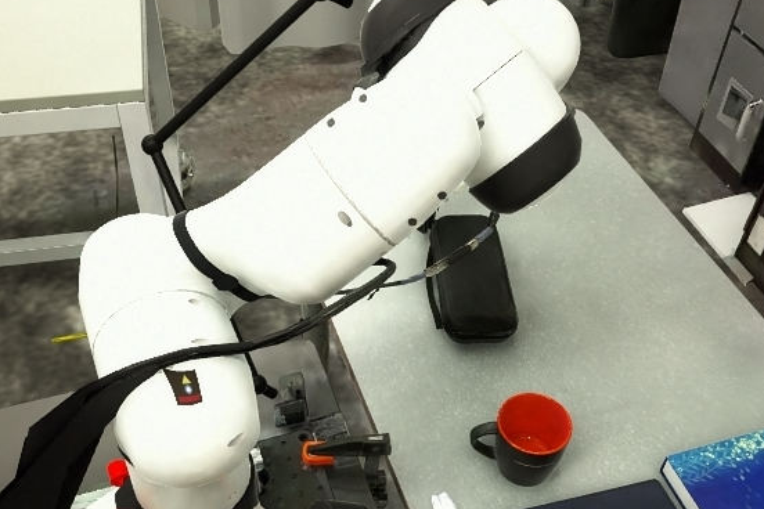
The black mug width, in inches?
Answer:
roughly 4.3 in
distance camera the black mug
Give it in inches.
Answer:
Close to 39.7 in.
